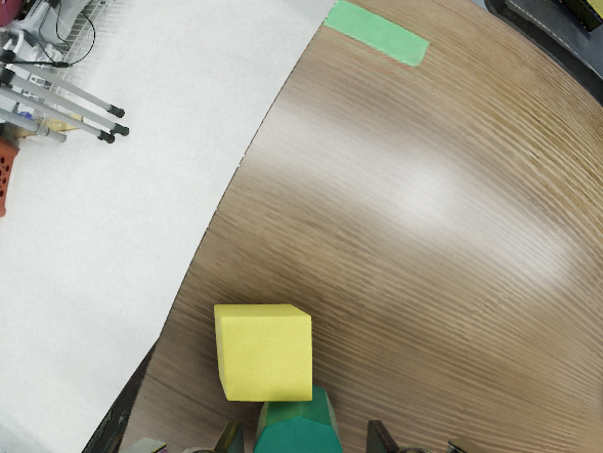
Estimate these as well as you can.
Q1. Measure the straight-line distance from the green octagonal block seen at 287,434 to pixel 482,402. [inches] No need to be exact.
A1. 5 inches

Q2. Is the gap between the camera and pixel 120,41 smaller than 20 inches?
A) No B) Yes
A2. A

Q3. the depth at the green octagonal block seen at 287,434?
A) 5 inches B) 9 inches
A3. A

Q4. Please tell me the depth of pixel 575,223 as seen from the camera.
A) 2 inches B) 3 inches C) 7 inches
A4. C

